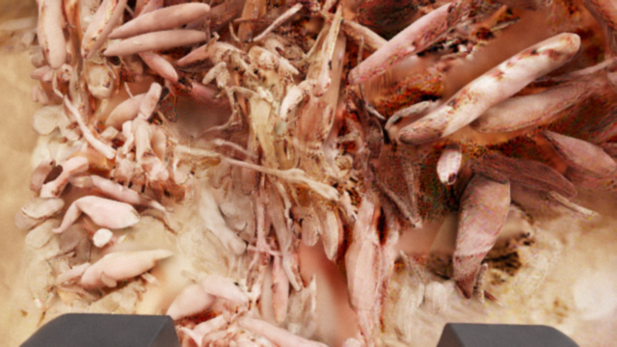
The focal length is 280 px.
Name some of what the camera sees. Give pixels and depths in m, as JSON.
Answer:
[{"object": "root", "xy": [277, 294], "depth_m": 0.226}]

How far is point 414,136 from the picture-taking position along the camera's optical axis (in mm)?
171

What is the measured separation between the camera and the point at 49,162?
273 mm

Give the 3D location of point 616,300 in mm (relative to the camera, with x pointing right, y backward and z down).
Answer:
(222, -203, 91)

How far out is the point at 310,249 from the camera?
0.791 ft

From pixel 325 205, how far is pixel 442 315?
124 mm

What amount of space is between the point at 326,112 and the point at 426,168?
0.094 metres

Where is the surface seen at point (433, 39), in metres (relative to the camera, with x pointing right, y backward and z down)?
(0.073, -0.166, -0.079)

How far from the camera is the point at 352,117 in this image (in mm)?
212

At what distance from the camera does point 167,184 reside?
0.270 meters

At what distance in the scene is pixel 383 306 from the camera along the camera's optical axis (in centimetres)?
22.4

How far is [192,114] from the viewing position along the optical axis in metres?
0.278

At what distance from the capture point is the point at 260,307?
0.784 feet

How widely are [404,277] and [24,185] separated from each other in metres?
0.389

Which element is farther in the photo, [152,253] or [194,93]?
[194,93]

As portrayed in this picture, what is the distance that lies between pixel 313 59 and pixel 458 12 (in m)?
0.090

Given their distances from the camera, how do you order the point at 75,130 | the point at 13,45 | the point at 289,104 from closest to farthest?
the point at 289,104 → the point at 75,130 → the point at 13,45

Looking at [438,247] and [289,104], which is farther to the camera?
[438,247]
